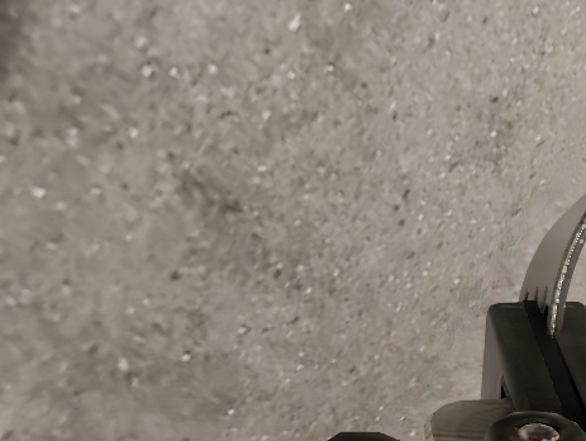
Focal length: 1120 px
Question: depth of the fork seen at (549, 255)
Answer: It's 16.6 cm away.

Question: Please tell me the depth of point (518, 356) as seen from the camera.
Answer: 14.8 cm from the camera.

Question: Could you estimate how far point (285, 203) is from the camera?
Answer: Estimated at 32.3 cm.

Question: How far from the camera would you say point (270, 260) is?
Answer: About 33.2 cm from the camera.

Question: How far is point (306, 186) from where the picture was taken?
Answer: 32.7 cm from the camera.

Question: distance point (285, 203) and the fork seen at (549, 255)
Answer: Approximately 16.3 cm.

